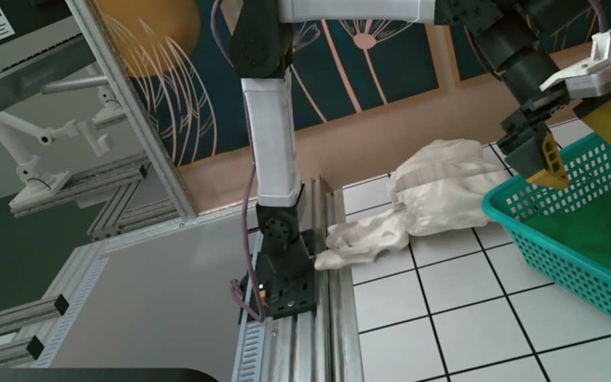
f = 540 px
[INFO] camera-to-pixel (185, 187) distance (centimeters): 116.3
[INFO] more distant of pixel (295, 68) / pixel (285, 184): pixel (295, 68)
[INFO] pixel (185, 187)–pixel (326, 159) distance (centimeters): 31.0
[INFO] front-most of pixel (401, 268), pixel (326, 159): pixel (401, 268)
